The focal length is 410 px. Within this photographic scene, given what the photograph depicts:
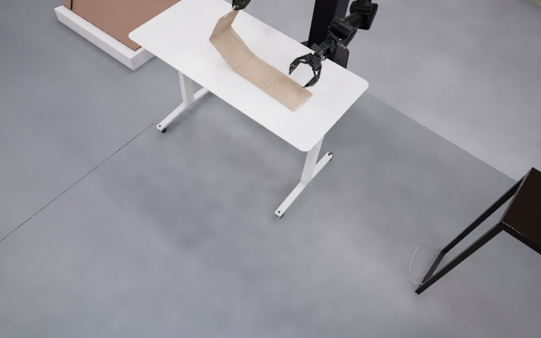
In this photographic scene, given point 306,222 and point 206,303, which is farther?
point 306,222

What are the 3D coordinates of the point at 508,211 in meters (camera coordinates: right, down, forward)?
(0.928, 0.166, 1.611)

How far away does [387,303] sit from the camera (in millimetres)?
2318

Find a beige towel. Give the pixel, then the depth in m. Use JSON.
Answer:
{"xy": [275, 86], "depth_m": 2.081}

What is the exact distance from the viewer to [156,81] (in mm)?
3105

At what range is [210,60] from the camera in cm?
215.8

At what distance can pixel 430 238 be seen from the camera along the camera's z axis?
2554 millimetres

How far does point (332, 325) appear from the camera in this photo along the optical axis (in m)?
2.231

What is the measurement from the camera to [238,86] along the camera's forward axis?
2071 millimetres

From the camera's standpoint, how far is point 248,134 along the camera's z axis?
2895 mm

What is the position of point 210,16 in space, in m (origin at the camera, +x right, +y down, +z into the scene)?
(-0.339, -0.869, 2.350)

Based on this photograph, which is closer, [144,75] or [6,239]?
[6,239]

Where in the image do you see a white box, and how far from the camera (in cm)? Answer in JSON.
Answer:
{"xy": [82, 26], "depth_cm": 319.9}

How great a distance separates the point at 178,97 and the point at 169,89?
0.111 meters

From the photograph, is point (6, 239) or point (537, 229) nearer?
point (537, 229)

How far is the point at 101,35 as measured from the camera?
3.157 m

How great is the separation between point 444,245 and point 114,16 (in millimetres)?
2936

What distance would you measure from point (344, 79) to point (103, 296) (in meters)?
1.732

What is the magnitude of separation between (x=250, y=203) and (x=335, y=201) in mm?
548
